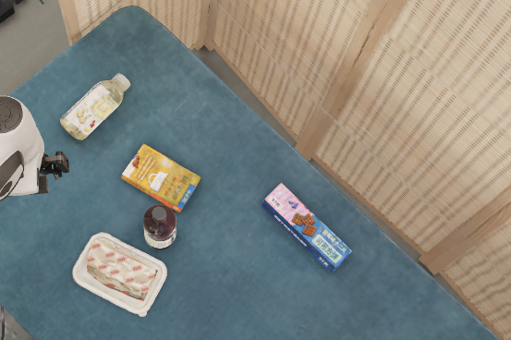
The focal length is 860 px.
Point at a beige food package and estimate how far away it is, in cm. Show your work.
Location: (134, 272)
Opposite edges: (88, 256), (151, 287)
Apparent size = sqrt((151 - 88)^2 + (287 - 256)^2) = 70 px
Physical size: about 14.9 cm
Depth = focal length * physical size / apparent size = 860 * 14.9 / 70 = 183.1 cm
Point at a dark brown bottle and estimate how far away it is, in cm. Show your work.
Location: (159, 239)
Opposite edges: (144, 227), (175, 227)
Apparent size = 175 - 144 = 31 px
Physical size: about 6.3 cm
Depth = focal length * physical size / apparent size = 860 * 6.3 / 31 = 174.8 cm
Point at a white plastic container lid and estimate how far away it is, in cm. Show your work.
Location: (134, 303)
Opposite edges: (81, 253), (158, 292)
Apparent size = sqrt((158 - 81)^2 + (292 - 253)^2) = 86 px
Physical size: about 18.5 cm
Depth = focal length * physical size / apparent size = 860 * 18.5 / 86 = 185.0 cm
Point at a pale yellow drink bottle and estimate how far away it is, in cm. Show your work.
Location: (103, 91)
Opposite edges: (68, 132), (119, 83)
Apparent size = sqrt((119 - 68)^2 + (132 - 83)^2) = 71 px
Physical size: about 15.8 cm
Depth = focal length * physical size / apparent size = 860 * 15.8 / 71 = 191.4 cm
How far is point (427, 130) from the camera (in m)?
2.046
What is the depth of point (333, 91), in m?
2.258
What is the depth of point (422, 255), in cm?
261.5
